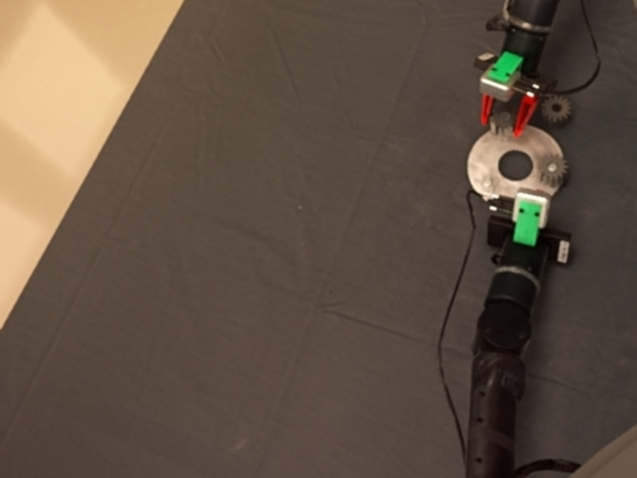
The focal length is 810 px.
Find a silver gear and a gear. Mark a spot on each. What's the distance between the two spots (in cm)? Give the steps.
Silver gear: at (505, 126), depth ≈ 114.1 cm
Gear: at (563, 167), depth ≈ 111.9 cm
Offset in the image plane ≈ 9.6 cm
Depth offset = 114.1 - 111.9 = 2.2 cm
Straight-line distance = √(offset in the image plane² + depth offset²) = √(9.6² + 2.2²) = 9.8 cm
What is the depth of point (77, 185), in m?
2.42
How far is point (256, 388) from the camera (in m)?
1.08
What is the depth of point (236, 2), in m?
1.43
